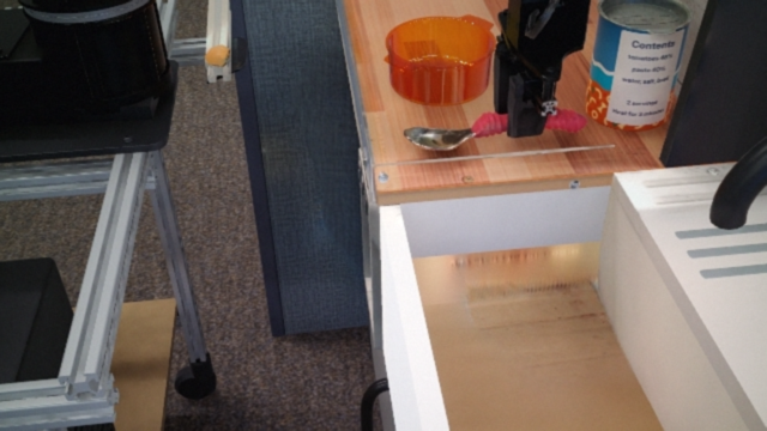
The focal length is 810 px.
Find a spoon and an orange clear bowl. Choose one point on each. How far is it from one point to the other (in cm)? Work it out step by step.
Spoon: pixel (453, 139), depth: about 56.5 cm
Orange clear bowl: pixel (450, 50), depth: about 67.6 cm
Gap across the image: about 8.5 cm
Depth gap = 67.6 - 56.5 = 11.1 cm
Straight-line distance = sqrt(gap across the image^2 + depth gap^2) = sqrt(8.5^2 + 11.1^2) = 14.0 cm
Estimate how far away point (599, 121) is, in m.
0.600
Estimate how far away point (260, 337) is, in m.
1.157
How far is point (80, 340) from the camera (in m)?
0.442
